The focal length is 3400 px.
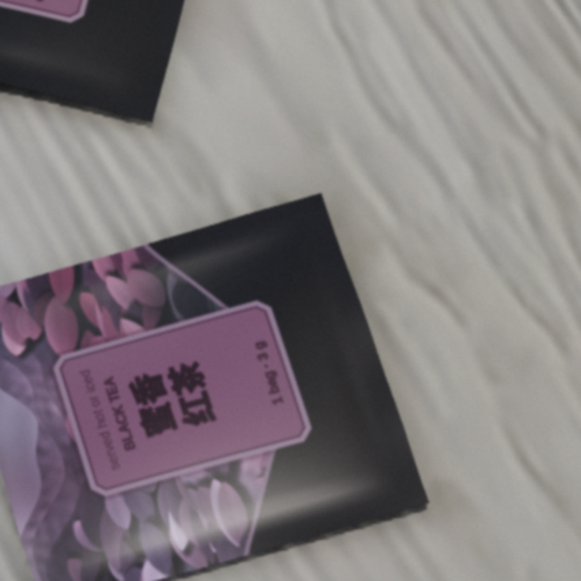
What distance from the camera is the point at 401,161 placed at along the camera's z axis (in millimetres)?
793

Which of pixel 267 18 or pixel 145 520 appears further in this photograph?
pixel 267 18

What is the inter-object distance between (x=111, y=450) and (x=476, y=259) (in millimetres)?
97

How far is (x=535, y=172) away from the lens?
31.21 inches

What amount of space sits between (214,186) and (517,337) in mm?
79

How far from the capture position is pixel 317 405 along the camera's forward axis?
0.761m

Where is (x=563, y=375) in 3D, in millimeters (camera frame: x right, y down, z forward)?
(62, 19, 772)

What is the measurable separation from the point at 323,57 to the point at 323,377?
8.4cm

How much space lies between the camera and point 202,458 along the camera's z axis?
0.755 meters

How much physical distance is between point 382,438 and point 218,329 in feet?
0.147

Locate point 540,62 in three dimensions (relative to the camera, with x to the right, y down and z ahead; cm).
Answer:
(5.9, -5.4, 80.5)

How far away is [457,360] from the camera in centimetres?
77.3

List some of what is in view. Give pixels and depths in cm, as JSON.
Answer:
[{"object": "pink label black packet", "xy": [169, 431], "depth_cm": 75.7}]

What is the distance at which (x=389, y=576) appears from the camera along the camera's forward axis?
751mm

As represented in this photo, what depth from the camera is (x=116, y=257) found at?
77.8 centimetres

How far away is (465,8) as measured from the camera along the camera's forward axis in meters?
0.810
